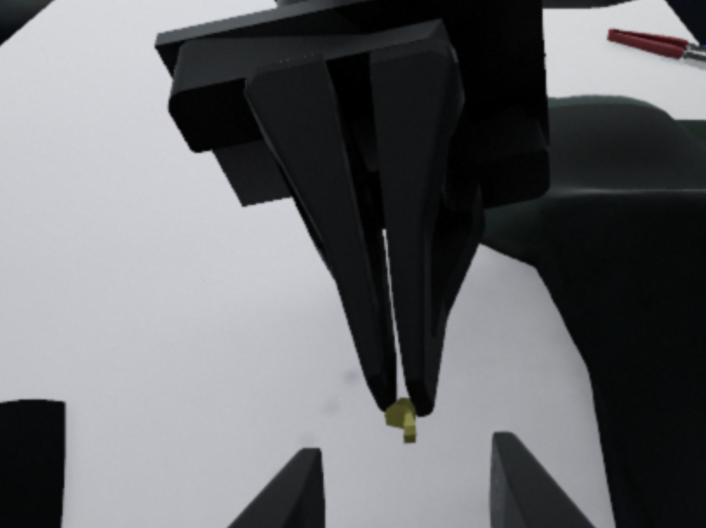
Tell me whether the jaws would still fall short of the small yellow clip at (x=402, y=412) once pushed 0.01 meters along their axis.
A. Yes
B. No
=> A. Yes
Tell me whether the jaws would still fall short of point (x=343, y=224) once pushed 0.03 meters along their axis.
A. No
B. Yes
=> B. Yes
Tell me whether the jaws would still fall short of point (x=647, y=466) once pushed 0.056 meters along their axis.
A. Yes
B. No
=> A. Yes
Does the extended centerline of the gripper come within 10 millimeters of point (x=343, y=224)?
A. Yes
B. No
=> B. No
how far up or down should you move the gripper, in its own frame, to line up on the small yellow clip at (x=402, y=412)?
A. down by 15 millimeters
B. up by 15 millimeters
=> A. down by 15 millimeters
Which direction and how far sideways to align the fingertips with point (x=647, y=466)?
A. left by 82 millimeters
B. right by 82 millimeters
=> B. right by 82 millimeters
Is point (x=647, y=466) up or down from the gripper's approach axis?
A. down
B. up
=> A. down
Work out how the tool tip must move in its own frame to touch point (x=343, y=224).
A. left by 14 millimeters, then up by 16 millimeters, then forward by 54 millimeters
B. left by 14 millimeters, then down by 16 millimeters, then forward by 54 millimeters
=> A. left by 14 millimeters, then up by 16 millimeters, then forward by 54 millimeters
